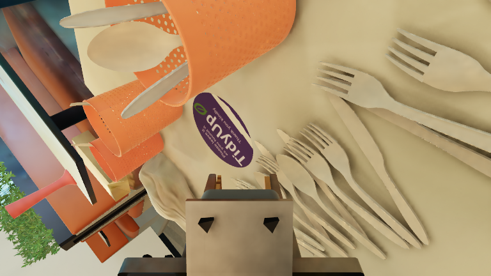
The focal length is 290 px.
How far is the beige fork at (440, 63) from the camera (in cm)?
16.6
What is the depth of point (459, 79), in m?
0.17
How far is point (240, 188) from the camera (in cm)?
43.2
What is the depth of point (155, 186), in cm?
59.8
